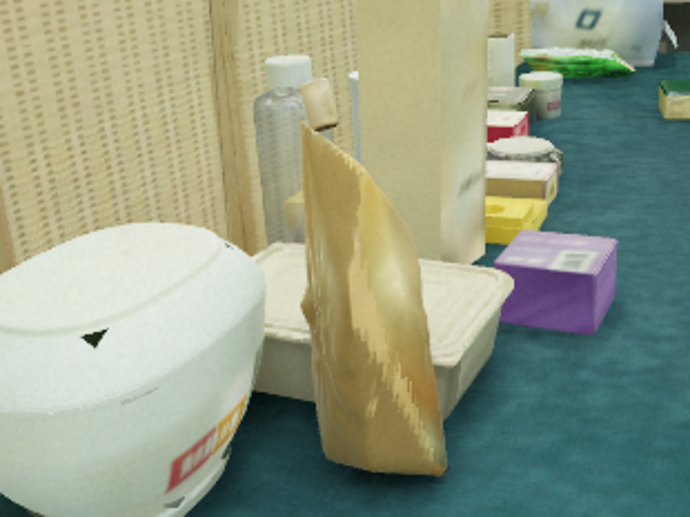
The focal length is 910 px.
Query: How far from the camera would you say the white rounded container at (170, 324) is? Report lengths in metres.
Result: 0.402
Query: Is the camera closer to the brown pouch at (379, 431) than to the purple box at (579, 268)?
Result: Yes.
Query: Checking: how far is the white rounded container at (170, 324) from pixel (145, 188)? Report lengths in metres.
Result: 0.983
Query: am i right that pixel (145, 188) is further from camera than pixel (412, 181)
Result: Yes.
Query: Give an estimate of the distance between pixel (61, 90) and the brown pouch at (379, 431). Report lengths in metres.
Result: 0.898
Query: hey which is further back, pixel (479, 252) or pixel (92, 306)
Result: pixel (479, 252)
Query: Pixel (61, 90) or pixel (501, 186): which one is farther away from the camera?
Result: pixel (61, 90)
Query: What's the depth to pixel (12, 326)? Report lengths in metres.
Result: 0.384
